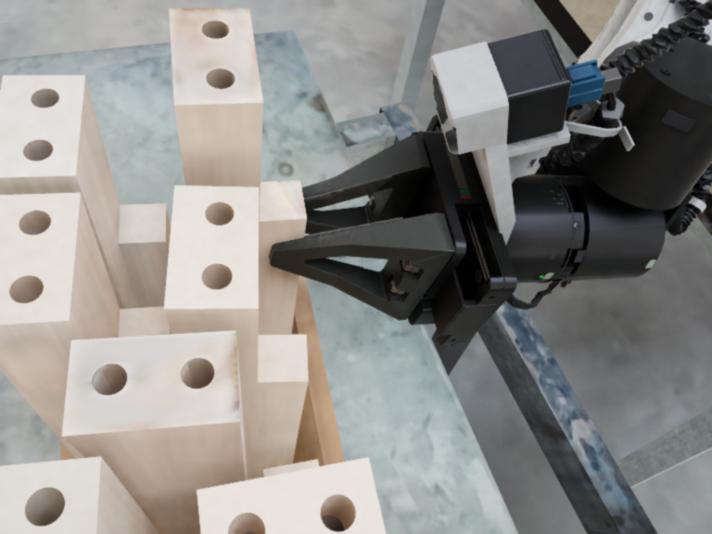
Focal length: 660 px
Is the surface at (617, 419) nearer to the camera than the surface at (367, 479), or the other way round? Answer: the surface at (367, 479)
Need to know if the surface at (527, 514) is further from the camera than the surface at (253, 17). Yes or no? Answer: no
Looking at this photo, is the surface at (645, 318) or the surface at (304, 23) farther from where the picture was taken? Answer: the surface at (304, 23)
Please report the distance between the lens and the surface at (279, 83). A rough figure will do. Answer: 80cm
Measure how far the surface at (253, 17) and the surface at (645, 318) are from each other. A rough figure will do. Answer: 139cm
